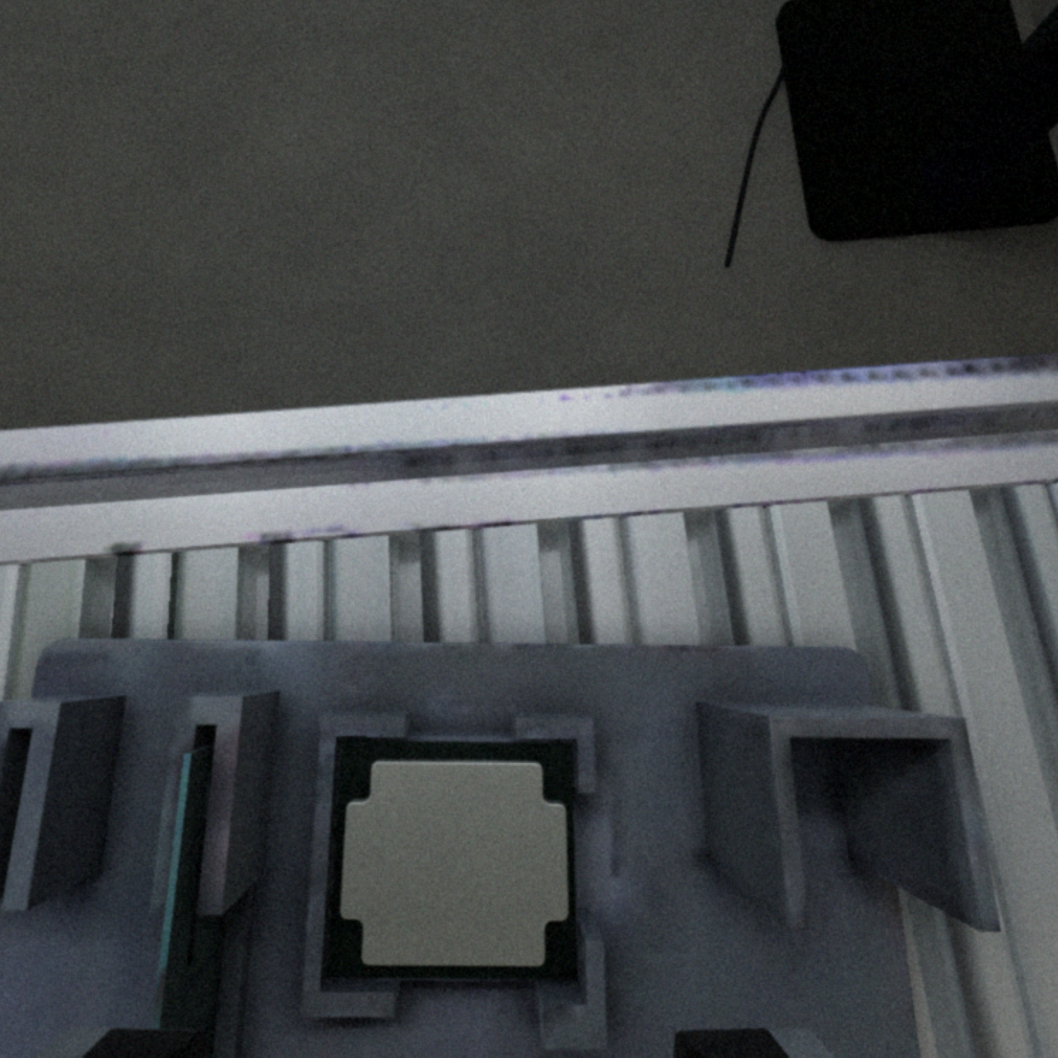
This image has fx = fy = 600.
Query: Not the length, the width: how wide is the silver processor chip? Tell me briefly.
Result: Maybe 0.053 m.
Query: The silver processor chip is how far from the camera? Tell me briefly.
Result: About 0.133 m.
